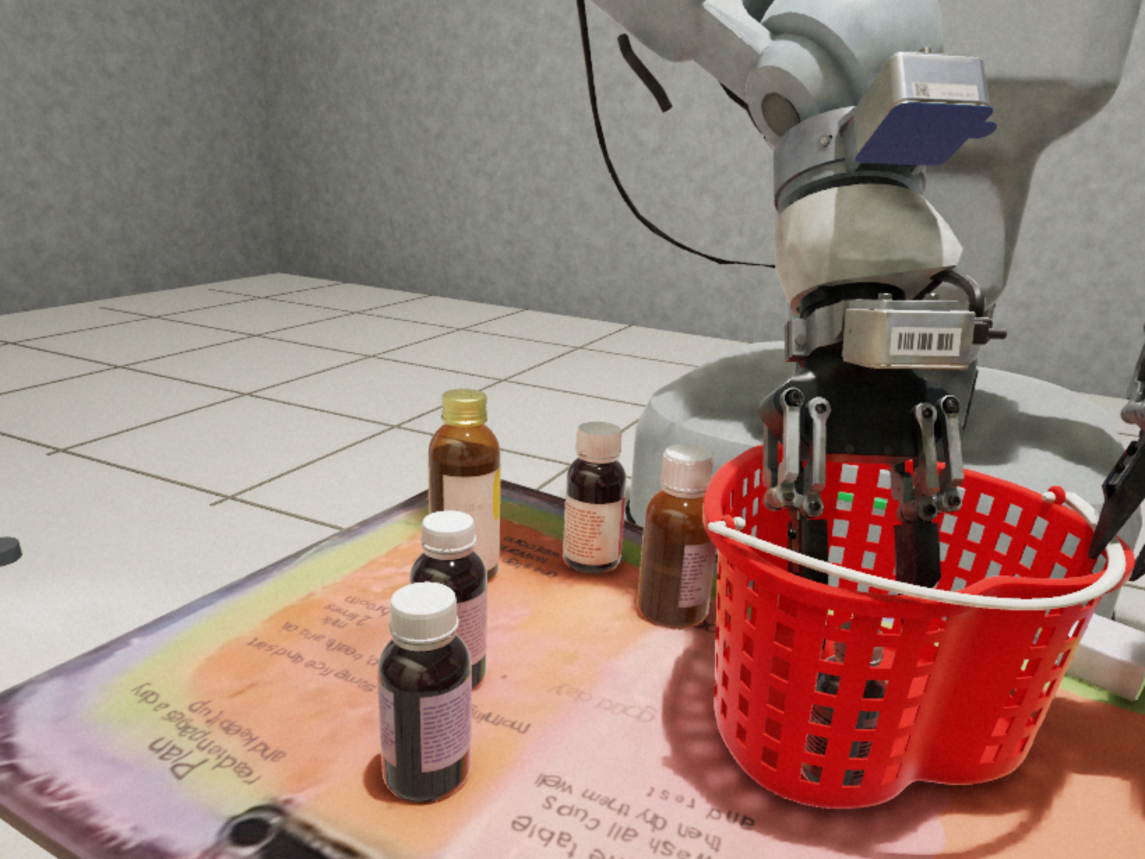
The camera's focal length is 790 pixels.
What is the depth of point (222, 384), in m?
1.805
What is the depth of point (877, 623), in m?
0.329
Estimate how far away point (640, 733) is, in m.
0.424
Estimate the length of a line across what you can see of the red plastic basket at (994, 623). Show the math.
Physical size ≈ 18.9 cm
Edges: (716, 617), (1072, 659)
Size in the image = sqrt((1072 - 716)^2 + (659 - 617)^2) = 358 px
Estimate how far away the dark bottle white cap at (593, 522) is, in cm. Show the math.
Physical size ≈ 8.3 cm
Edges: (591, 573), (597, 463)
Size in the image = sqrt((597 - 591)^2 + (573 - 463)^2) = 110 px
Depth = focal length * physical size / size in the image = 790 * 8.3 / 110 = 59.6 cm
